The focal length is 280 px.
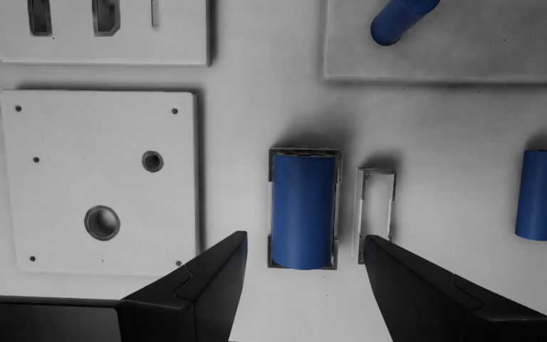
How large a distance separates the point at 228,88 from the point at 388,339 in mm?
186

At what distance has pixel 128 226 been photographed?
0.164 metres

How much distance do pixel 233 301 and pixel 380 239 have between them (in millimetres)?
55

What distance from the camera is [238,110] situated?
0.531 ft

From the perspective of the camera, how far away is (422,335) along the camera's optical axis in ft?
0.227

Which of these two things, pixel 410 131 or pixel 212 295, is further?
pixel 410 131

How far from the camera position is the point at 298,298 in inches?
6.91

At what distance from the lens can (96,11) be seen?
149 millimetres

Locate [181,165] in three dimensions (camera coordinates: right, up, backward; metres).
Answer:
(-0.053, 0.003, -0.158)

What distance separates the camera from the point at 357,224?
16.2 centimetres

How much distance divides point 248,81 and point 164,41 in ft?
0.163

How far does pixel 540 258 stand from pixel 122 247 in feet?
0.832

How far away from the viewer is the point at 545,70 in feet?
0.463

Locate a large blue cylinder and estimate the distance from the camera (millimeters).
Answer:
(307, 177), 132 millimeters

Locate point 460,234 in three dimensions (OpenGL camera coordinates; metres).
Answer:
(0.114, -0.039, -0.167)

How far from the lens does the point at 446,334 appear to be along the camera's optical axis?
0.061 m

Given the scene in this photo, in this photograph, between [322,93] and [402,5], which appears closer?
[402,5]

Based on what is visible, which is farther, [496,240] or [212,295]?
[496,240]
